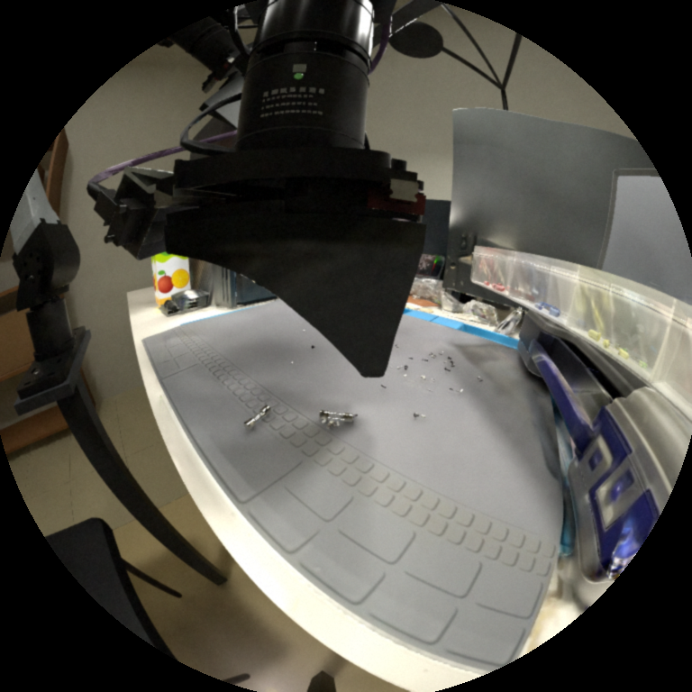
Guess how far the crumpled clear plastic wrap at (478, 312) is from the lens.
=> 402 mm
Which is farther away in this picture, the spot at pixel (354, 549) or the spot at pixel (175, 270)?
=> The spot at pixel (175, 270)
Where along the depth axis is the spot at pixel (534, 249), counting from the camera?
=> 298 mm
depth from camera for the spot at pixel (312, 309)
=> 101 mm
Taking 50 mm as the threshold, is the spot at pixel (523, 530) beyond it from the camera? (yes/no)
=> Yes
